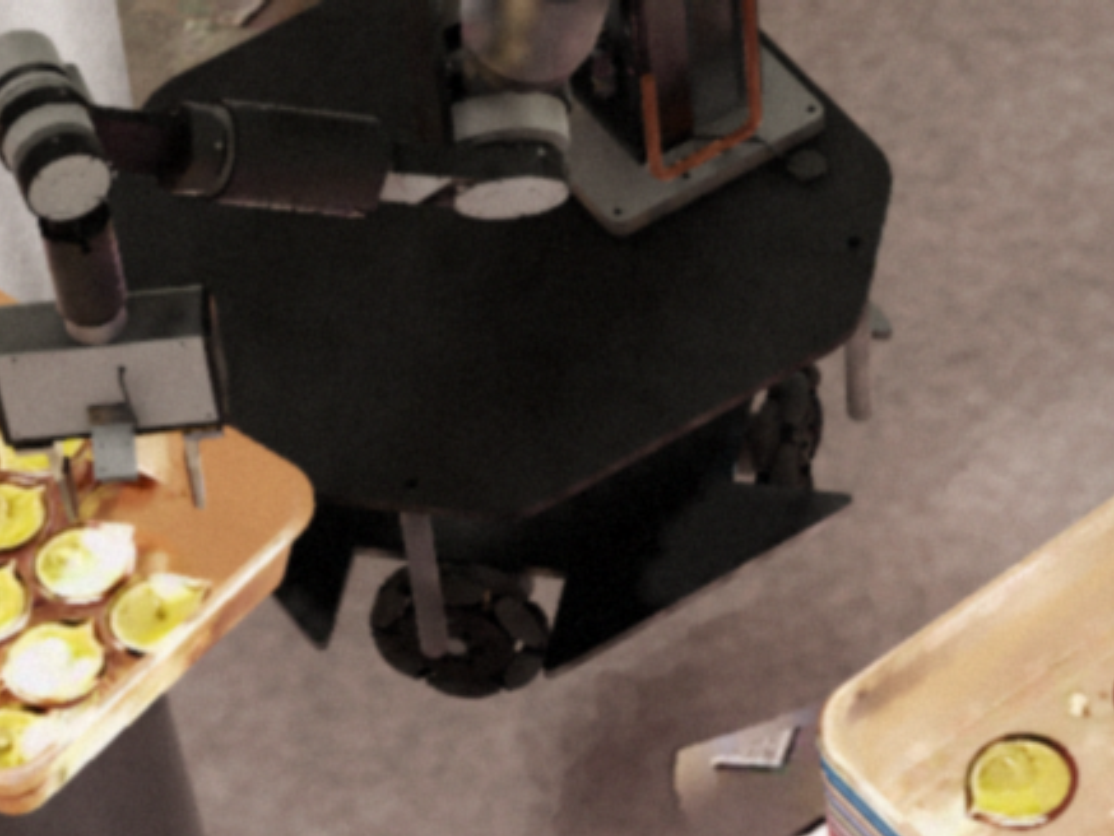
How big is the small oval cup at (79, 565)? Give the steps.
Real span ≈ 7.0 cm
Edge pixels: (30, 565), (135, 565)
Apparent span = 135 − 30 = 105 px
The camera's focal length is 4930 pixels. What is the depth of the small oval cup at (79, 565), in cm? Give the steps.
Distance from the camera = focal length × real span ÷ apparent span = 4930 × 7.0 ÷ 105 = 328.7 cm
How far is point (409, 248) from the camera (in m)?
3.619
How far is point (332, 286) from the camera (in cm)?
360.2
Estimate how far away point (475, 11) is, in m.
2.955
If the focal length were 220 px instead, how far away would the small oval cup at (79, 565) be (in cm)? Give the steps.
Distance from the camera = focal length × real span ÷ apparent span = 220 × 7.0 ÷ 105 = 14.7 cm
